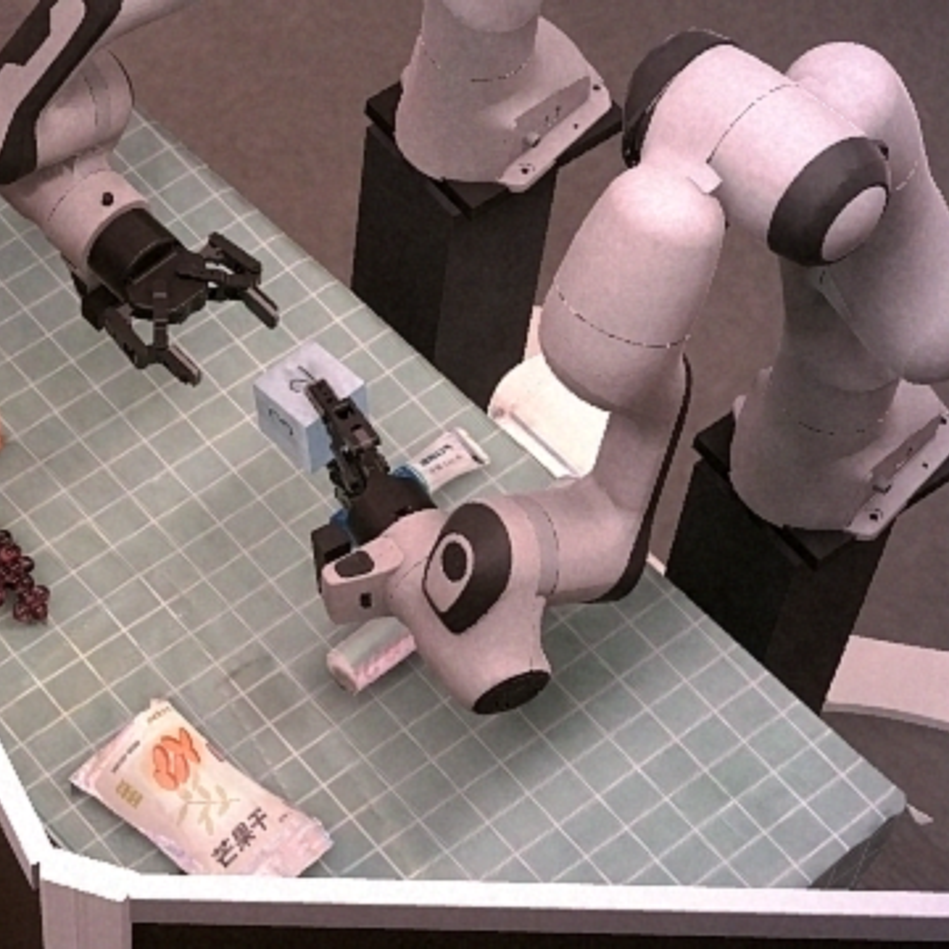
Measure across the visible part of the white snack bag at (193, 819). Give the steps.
Physical size ≈ 9.8 cm
Opposite edges: (167, 853), (235, 767)
Size in pixels = √((235 − 167)² + (853 − 767)²) = 110 px
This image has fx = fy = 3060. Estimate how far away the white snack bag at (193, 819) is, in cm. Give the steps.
Distance = focal length × physical size / size in pixels = 3060 × 9.8 / 110 = 272.6 cm
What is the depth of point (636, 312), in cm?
225.6
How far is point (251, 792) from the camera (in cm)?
265.7
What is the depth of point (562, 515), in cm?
245.1
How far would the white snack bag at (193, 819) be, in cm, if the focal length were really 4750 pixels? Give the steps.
Distance = focal length × physical size / size in pixels = 4750 × 9.8 / 110 = 423.2 cm
